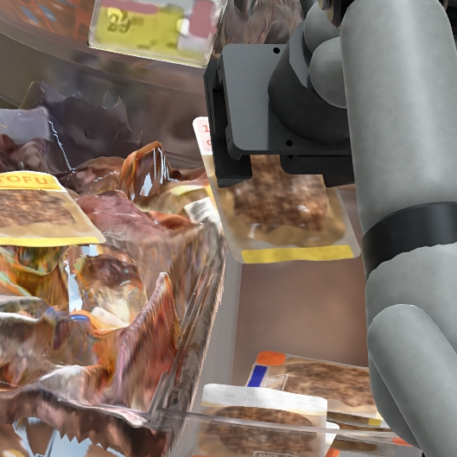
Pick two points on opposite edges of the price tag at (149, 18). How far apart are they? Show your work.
Actual size ≈ 8.2 cm
Endpoints: (93, 7), (217, 31)
Size in the image = √((217 - 93)² + (31 - 7)²) = 126 px
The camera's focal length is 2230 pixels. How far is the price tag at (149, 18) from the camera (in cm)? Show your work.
Distance from the camera = focal length · actual size / size in the image = 2230 · 8.2 / 126 = 145.1 cm
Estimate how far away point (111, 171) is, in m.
1.456
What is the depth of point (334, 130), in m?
1.196
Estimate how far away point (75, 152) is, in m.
1.526
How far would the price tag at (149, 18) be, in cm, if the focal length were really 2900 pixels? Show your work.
Distance from the camera = focal length · actual size / size in the image = 2900 · 8.2 / 126 = 188.7 cm
